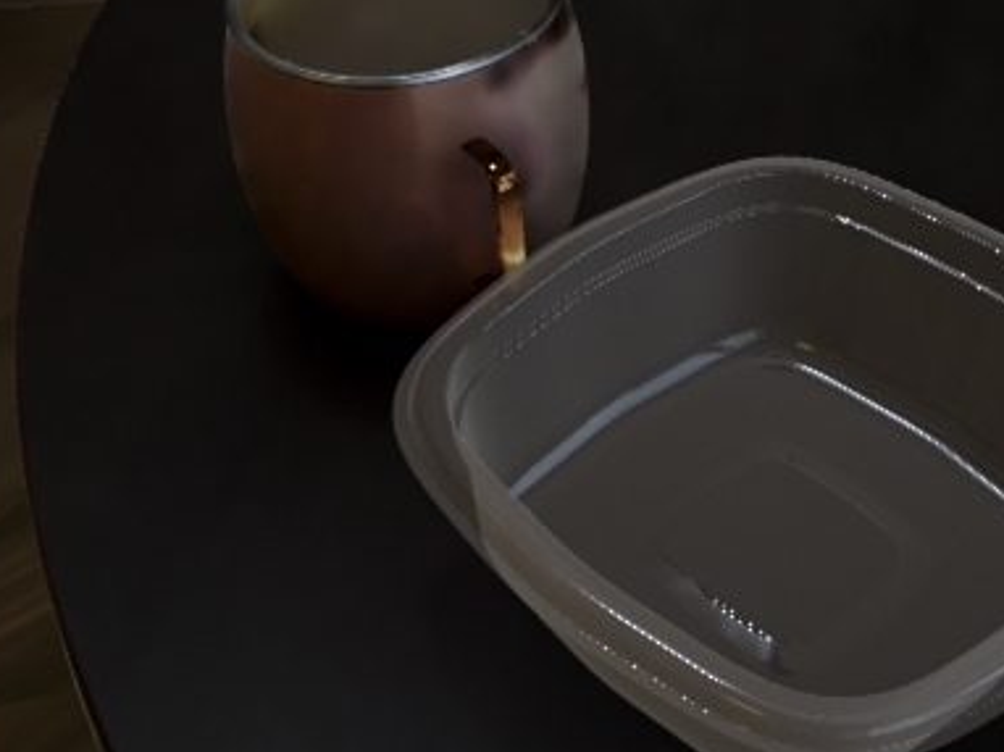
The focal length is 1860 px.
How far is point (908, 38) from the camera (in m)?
0.665
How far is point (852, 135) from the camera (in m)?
0.622
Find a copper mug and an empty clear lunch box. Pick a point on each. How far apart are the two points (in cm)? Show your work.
Copper mug: at (429, 14), depth ≈ 56.8 cm
Empty clear lunch box: at (774, 390), depth ≈ 53.0 cm
Offset in the image plane ≈ 15.1 cm
Depth offset = 56.8 - 53.0 = 3.8 cm
Distance = √(offset in the image plane² + depth offset²) = √(15.1² + 3.8²) = 15.6 cm
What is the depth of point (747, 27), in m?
0.671
